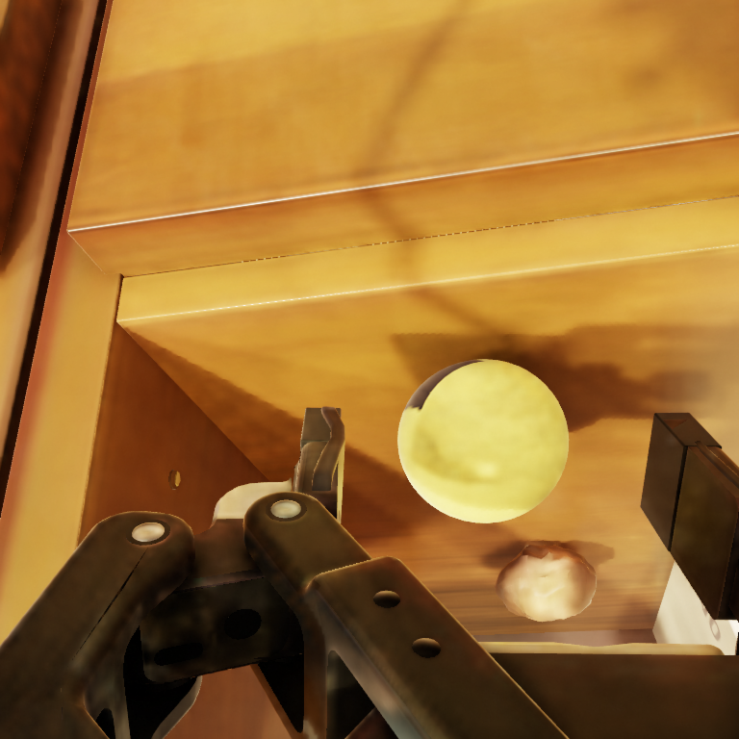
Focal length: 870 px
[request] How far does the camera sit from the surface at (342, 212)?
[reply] That's 175 mm.
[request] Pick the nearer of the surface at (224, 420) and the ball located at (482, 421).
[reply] The ball located at (482, 421) is in front.
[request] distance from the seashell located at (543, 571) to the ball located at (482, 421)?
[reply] Somewhere around 165 mm.
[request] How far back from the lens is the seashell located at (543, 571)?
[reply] Estimated at 322 mm.
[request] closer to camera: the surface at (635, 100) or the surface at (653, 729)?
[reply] Closer: the surface at (653, 729)
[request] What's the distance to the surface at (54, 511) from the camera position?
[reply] I'd say 171 mm.
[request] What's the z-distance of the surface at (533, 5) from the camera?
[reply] Close to 180 mm.
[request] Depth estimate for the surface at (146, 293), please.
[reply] Estimated at 191 mm.
